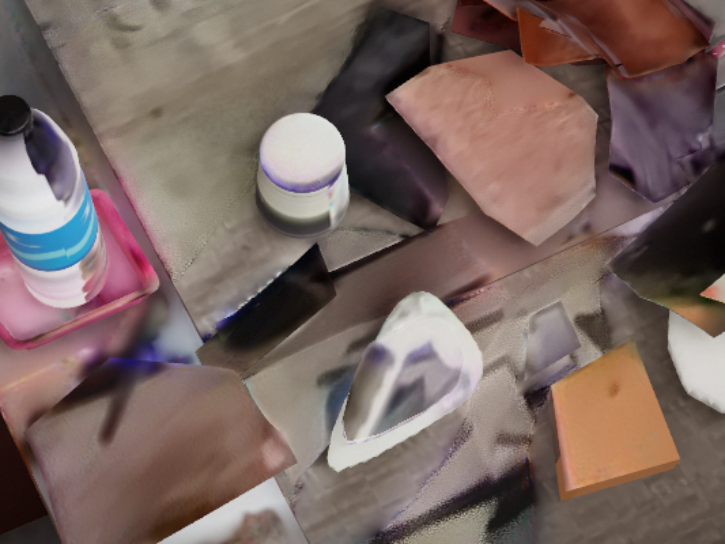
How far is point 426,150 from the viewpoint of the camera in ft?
5.200

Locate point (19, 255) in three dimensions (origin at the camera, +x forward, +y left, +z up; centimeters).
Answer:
(142.7, 27.3, 1.4)

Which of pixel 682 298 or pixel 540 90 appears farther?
pixel 540 90

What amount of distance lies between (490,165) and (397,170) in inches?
3.24

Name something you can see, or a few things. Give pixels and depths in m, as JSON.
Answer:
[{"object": "water bottle", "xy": [34, 214], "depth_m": 1.339}, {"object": "small white jar", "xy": [287, 187], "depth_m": 1.472}]

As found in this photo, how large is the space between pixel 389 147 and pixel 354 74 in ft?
0.263

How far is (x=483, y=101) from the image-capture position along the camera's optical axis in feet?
5.197

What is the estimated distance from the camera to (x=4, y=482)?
89.02 inches

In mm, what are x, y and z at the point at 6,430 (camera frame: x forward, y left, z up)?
(2286, 455, -202)

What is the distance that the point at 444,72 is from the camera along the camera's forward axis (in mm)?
1595

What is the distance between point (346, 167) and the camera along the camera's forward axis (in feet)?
5.140

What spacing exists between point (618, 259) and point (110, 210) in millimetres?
441

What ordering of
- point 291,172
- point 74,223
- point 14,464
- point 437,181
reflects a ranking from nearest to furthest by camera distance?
point 74,223, point 291,172, point 437,181, point 14,464

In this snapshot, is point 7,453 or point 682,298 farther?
point 7,453

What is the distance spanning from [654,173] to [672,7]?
0.169m

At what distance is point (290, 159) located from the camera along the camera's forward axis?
1.481m

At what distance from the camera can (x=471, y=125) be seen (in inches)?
61.95

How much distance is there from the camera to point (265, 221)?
61.19 inches
